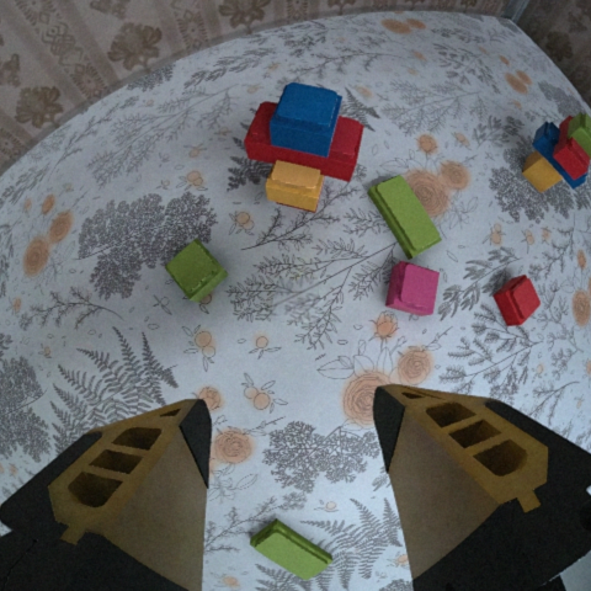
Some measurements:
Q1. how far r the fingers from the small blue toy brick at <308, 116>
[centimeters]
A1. Roughly 12.7 centimeters

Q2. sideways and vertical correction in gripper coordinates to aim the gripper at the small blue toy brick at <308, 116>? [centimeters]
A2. Right 1.2 centimeters / up 9.6 centimeters

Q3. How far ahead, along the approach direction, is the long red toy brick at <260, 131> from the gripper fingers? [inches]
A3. Roughly 4.1 inches

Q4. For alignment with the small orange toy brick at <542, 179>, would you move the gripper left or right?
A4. Right

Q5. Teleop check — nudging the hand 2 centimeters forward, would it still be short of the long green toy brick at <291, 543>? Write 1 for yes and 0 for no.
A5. 0

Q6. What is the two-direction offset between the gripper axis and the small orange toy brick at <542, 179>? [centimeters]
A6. Right 26.7 centimeters / up 8.8 centimeters

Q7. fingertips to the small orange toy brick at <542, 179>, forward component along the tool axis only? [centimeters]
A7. Roughly 16.9 centimeters

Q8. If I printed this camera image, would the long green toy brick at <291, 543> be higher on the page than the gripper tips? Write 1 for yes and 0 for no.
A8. 0

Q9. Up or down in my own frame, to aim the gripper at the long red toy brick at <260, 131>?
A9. Up

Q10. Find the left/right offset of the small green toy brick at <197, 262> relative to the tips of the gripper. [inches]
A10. Left 2.3 inches

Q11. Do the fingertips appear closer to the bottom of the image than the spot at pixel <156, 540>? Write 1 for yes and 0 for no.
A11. 0

